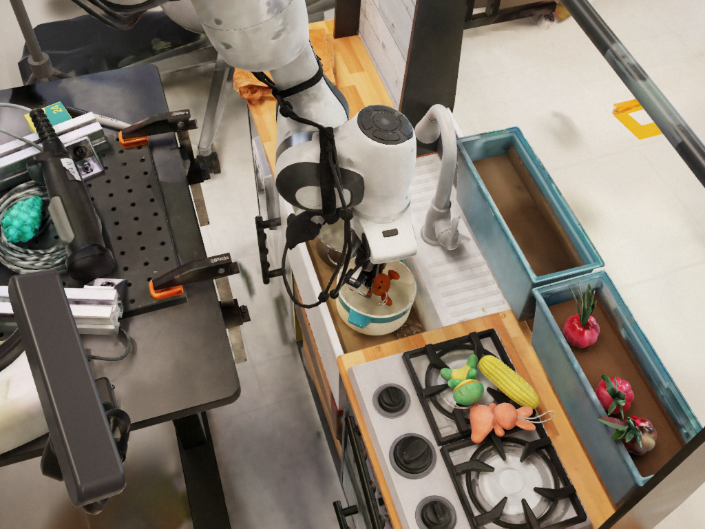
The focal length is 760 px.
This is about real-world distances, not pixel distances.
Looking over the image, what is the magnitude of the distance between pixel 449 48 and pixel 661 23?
1.657m

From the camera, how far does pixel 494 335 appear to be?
3.480 feet

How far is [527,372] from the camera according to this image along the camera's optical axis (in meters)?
1.057

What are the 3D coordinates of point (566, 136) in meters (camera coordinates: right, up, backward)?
(0.604, 0.363, -2.145)

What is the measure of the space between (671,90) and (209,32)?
6.189 ft

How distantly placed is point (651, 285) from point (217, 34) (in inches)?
56.05

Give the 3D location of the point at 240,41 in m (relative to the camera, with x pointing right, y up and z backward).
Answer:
(-0.111, 0.221, -0.752)

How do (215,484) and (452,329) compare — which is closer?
(452,329)

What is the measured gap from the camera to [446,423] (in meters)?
0.993

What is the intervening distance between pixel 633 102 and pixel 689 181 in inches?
12.54

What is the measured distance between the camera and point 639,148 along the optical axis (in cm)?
212.4

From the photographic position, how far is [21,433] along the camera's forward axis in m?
0.792

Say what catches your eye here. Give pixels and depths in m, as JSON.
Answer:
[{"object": "pink orange plushy", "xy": [501, 419], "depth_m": 0.954}, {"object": "toy grapes", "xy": [14, 229], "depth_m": 0.937}, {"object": "teal planter box", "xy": [524, 193], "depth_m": 1.082}, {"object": "stove knob", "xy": [387, 400], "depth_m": 0.994}, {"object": "gray faucet spout", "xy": [438, 118], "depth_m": 1.043}]

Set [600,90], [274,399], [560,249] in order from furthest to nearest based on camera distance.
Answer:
[600,90], [274,399], [560,249]

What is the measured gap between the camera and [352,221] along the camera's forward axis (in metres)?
1.029

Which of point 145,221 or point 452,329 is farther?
point 452,329

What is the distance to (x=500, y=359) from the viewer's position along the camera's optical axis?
1.052 metres

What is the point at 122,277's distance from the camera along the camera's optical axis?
93.9 cm
